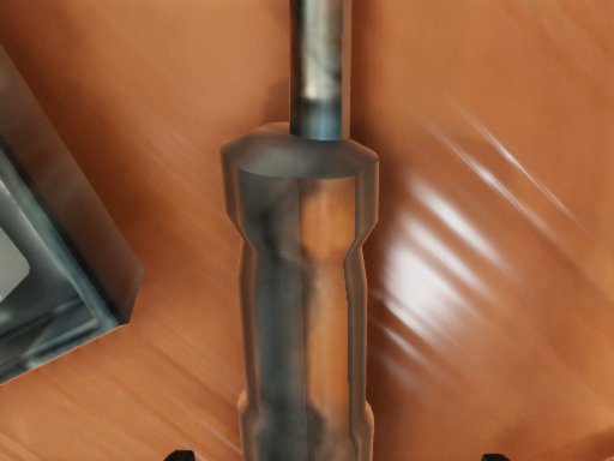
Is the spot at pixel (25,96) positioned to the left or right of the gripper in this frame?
left
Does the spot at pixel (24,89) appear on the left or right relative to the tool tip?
left
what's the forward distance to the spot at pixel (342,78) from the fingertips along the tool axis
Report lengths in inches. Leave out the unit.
0.2
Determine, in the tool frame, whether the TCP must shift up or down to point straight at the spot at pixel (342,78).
up
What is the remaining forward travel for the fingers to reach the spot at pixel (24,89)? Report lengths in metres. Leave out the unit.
0.007
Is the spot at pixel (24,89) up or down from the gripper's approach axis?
up
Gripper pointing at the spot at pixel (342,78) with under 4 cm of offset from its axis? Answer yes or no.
no
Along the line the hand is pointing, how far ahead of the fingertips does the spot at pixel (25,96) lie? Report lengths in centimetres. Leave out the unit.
0.6
